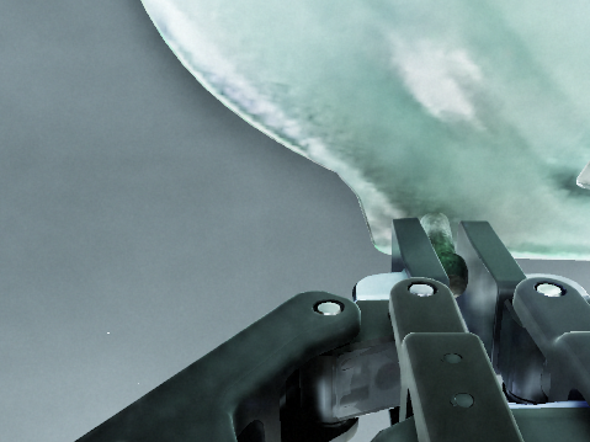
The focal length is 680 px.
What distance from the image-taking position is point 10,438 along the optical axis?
30.3 cm

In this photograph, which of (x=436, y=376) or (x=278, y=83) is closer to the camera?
(x=436, y=376)

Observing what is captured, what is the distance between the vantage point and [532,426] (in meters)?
0.09

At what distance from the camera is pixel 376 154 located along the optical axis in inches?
6.29

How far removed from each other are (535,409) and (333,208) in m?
0.11

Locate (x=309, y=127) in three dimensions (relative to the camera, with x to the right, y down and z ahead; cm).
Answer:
(0.3, -2.1, 15.5)

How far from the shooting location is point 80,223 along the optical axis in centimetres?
20.9

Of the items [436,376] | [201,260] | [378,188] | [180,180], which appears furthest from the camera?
[201,260]

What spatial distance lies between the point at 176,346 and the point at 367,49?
0.15m

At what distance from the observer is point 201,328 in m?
0.24

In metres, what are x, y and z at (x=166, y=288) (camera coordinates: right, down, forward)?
(-0.043, 0.023, 0.230)

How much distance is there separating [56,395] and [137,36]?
17.2 centimetres

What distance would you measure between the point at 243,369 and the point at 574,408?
48 mm

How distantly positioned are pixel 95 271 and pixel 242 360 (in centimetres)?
13.2

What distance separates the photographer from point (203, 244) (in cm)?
21.5

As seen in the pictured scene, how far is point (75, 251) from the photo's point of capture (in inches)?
8.59

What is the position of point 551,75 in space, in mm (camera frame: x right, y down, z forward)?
(55, -31, 145)

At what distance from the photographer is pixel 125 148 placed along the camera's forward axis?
7.43 inches

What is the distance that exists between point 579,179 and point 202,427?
11.9cm

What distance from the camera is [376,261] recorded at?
220 millimetres

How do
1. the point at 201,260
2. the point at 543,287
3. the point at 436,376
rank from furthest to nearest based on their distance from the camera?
the point at 201,260 > the point at 543,287 > the point at 436,376

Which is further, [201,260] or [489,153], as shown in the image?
[201,260]

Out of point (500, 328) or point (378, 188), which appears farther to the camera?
point (378, 188)
